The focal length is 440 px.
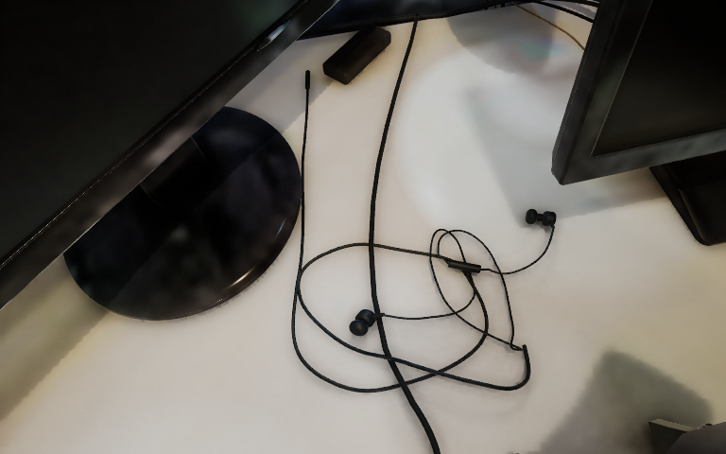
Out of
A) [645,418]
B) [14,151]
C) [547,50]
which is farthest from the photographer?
[547,50]

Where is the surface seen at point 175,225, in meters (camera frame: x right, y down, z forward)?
(-0.154, -0.001, 0.365)

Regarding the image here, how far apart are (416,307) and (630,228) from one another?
7.34 inches

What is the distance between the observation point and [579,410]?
0.971 feet

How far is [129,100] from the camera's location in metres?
0.25

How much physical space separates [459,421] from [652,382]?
0.13m

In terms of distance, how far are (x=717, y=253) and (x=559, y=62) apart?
23.0 centimetres

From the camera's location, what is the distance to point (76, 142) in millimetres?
236

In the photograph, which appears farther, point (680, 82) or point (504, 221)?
point (504, 221)

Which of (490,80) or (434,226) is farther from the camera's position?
(490,80)

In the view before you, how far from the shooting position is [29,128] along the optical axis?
213mm

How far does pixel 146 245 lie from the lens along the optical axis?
1.179ft

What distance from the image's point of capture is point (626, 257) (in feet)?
1.14

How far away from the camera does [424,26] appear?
0.49 m

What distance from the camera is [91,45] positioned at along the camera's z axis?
0.22 metres

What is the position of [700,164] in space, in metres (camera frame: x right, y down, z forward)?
(0.279, -0.052, 0.368)

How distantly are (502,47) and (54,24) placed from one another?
40.7cm
